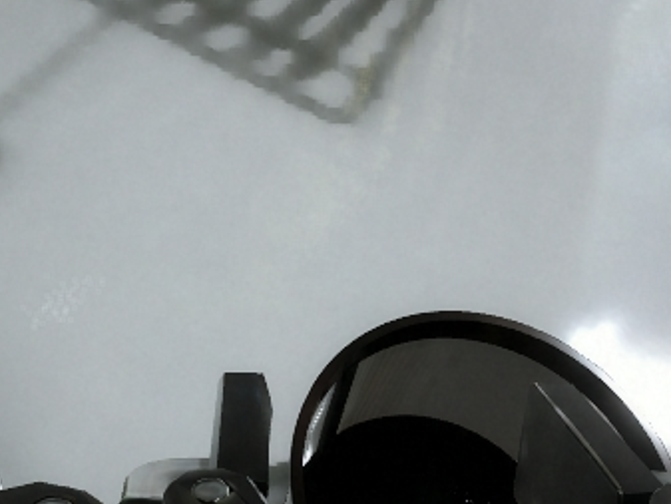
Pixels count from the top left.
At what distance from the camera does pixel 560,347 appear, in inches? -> About 9.8 in.
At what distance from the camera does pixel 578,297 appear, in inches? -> About 12.7 in.
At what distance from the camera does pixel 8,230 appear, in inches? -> About 11.2 in.
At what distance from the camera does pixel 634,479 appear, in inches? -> About 5.4 in.
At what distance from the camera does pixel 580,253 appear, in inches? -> About 13.1 in.
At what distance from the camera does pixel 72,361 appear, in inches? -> About 10.5 in.
